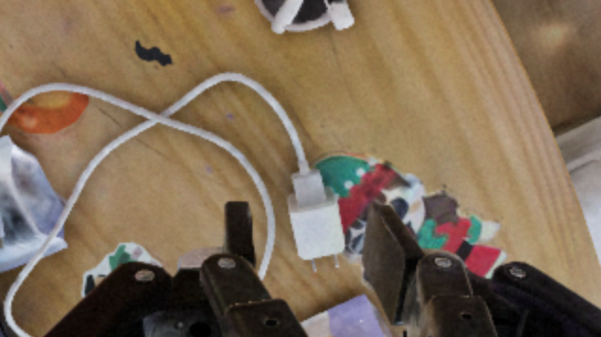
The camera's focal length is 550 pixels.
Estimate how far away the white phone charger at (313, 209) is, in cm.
29.7
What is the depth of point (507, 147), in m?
0.297
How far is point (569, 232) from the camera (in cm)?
32.0
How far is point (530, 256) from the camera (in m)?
0.327
